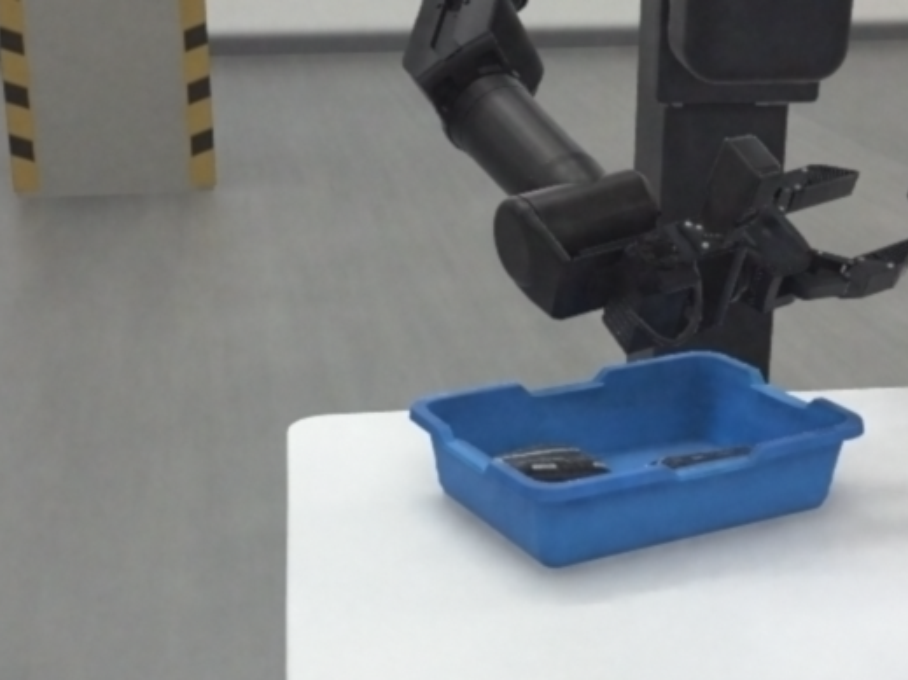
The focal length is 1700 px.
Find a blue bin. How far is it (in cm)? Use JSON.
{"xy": [714, 401], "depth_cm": 155.0}
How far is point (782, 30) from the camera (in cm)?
176.9
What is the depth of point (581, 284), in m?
1.339
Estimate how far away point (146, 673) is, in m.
2.738
